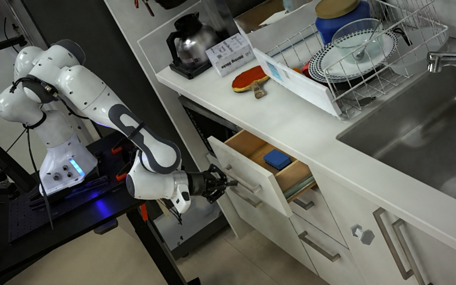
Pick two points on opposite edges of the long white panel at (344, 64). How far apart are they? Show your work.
True size ≈ 50.4 cm
Opposite edges: (287, 89), (440, 23)
Size in pixels = √((440 - 287)² + (89 - 23)²) = 167 px
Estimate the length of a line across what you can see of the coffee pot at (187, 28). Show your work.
True size ≈ 18.8 cm
Opposite edges: (170, 51), (214, 30)
Size in pixels = √((214 - 170)² + (51 - 30)²) = 49 px
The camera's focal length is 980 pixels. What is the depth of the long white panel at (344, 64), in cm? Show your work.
Distance from the camera = focal length · true size / size in pixels = 980 · 50.4 / 167 = 295.8 cm
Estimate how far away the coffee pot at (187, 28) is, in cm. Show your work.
Distance from the camera = focal length · true size / size in pixels = 980 · 18.8 / 49 = 376.0 cm
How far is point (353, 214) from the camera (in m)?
2.829
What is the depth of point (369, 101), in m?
2.867
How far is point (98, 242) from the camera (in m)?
4.808
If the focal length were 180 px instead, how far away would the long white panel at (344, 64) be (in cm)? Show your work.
Distance from the camera = focal length · true size / size in pixels = 180 · 50.4 / 167 = 54.3 cm
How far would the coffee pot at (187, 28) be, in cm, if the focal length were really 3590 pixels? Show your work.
Distance from the camera = focal length · true size / size in pixels = 3590 · 18.8 / 49 = 1377.4 cm
